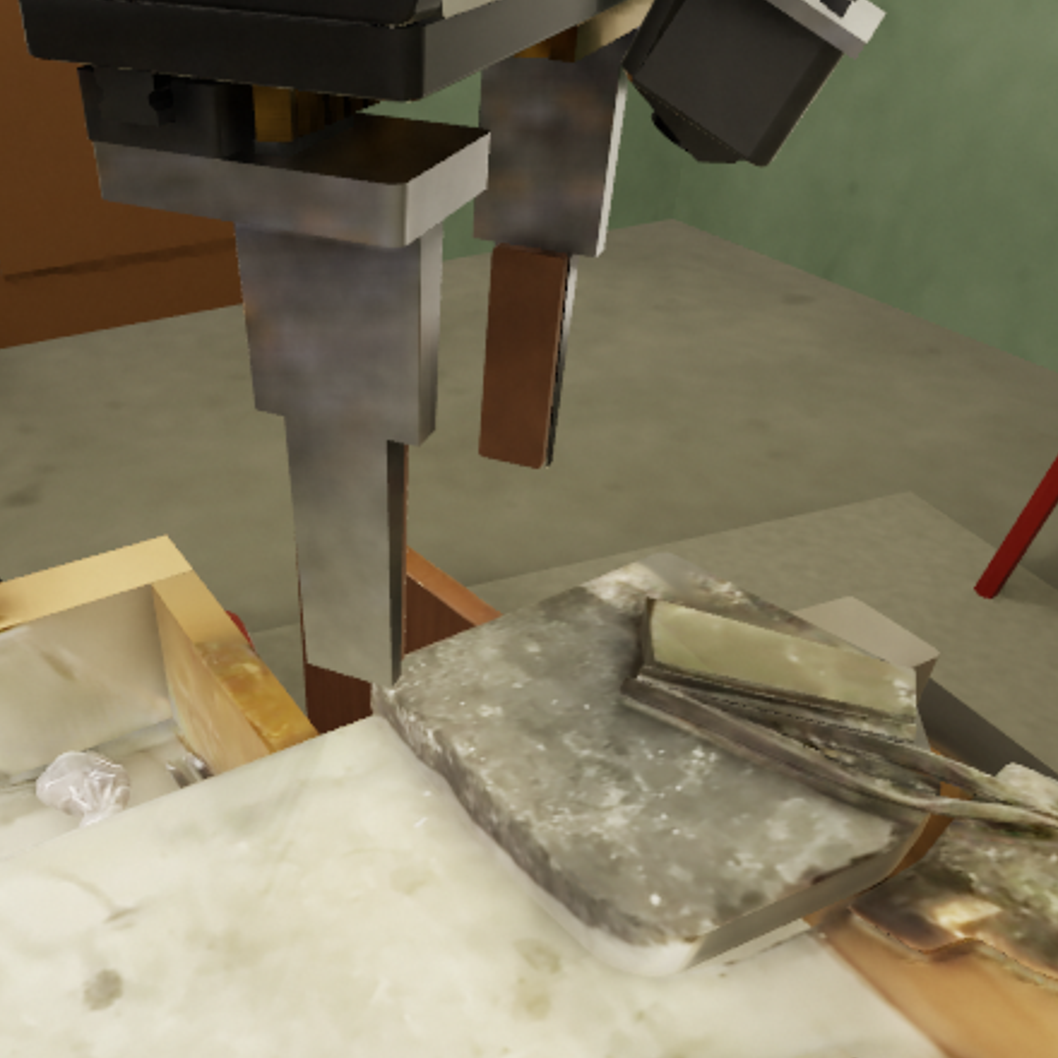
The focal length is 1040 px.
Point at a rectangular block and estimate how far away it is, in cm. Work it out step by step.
Pixel: (797, 679)
Edges: (640, 629), (915, 698)
Span in the image = sqrt((915 - 640)^2 + (698 - 629)^2) = 284 px
Actual span ≈ 7.2 cm
Depth = focal length * actual span / span in the image = 1040 * 7.2 / 284 = 26.4 cm
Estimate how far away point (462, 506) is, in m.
1.86
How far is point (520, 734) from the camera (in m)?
0.27
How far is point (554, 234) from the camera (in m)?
0.20
